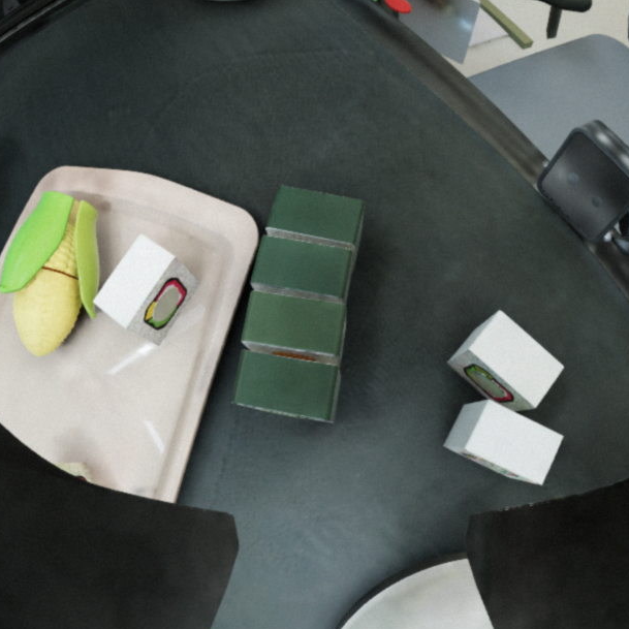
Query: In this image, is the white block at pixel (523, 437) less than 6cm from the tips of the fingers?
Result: No
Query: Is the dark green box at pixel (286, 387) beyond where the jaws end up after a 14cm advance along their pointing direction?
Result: No
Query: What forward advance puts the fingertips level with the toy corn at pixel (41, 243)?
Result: 8.5cm
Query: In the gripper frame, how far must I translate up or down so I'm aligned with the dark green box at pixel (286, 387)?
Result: Up: 1.1cm
